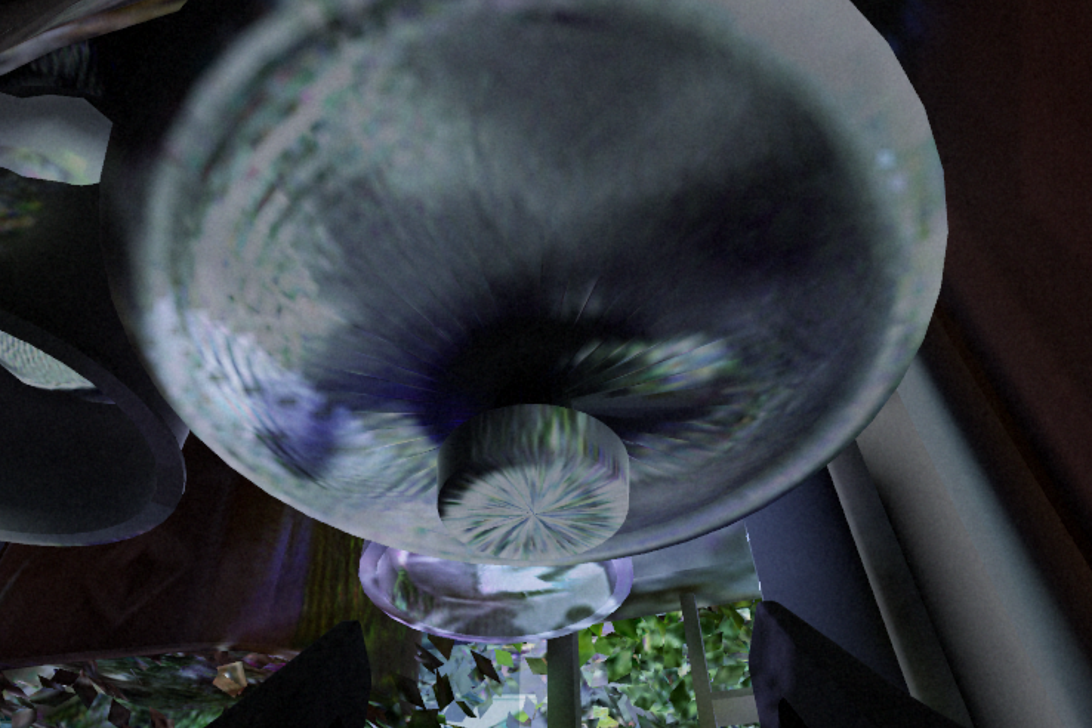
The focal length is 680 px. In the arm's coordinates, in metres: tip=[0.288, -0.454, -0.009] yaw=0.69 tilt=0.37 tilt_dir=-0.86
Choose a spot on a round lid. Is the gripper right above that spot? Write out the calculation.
Round lid: at (394, 295)
Where the gripper would land: (553, 495)
Offset right in the picture: about -0.030 m
Offset up in the picture: about 0.025 m
Picture right, in the arm's axes = (cos(yaw), sin(yaw)) = (cos(0.69), sin(0.69)) = (0.771, 0.637)
Picture up, in the arm's axes = (-sin(yaw), cos(yaw)) = (-0.637, 0.771)
Move = offset right * picture right + offset up * picture up = -0.030 * (0.771, 0.637) + 0.025 * (-0.637, 0.771) = (-0.039, 0.000) m
New position = tip + move = (0.288, -0.454) + (-0.039, 0.000) = (0.249, -0.454) m
Length of the move = sqrt((-0.039)^2 + 0.000^2) = 0.039 m
Lined up (within 0.02 m)? 0.039 >= 0.02, so no
